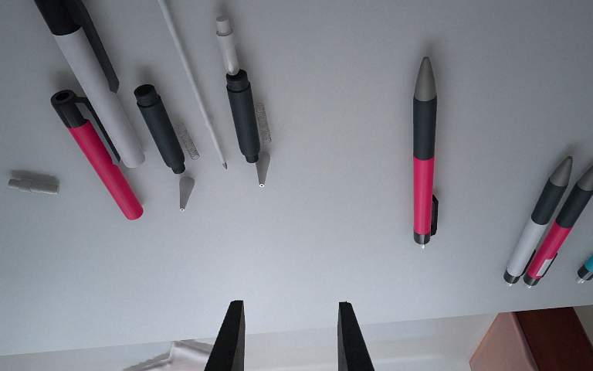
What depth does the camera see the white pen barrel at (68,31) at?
0.135 m

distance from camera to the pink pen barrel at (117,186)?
0.197 m

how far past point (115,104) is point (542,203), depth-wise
0.063 m

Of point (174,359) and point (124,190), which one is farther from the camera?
point (174,359)

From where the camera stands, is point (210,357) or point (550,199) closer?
point (210,357)

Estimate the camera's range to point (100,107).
0.159 m

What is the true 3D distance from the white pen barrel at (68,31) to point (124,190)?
0.086 m

